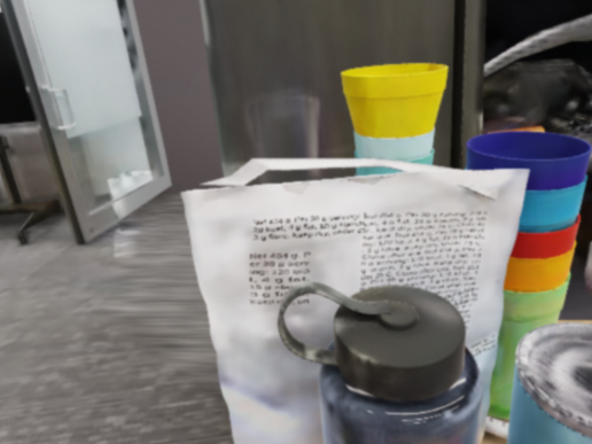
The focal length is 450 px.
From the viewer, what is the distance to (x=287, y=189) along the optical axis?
10.48 inches

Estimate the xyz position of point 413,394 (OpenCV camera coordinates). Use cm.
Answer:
(5.6, 8.2, 21.4)

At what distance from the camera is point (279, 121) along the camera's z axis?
698 millimetres

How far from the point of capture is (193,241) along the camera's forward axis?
269 millimetres

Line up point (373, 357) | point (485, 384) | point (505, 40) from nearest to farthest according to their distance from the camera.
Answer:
point (373, 357) < point (485, 384) < point (505, 40)

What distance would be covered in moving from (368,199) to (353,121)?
0.120m

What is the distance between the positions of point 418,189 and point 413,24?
49.9cm

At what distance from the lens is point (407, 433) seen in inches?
8.38

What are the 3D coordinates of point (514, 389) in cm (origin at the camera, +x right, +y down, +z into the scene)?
(12.2, 9.3, 24.8)

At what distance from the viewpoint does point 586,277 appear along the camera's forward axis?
32.34 inches

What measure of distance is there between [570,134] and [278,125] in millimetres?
587

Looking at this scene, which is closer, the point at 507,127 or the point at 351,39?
the point at 351,39

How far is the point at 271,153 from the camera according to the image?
28.18 inches

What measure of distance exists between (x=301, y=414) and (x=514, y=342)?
18.9cm

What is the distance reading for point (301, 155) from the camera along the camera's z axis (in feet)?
2.378

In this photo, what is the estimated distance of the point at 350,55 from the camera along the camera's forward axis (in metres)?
0.678

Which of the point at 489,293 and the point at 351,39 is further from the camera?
the point at 351,39
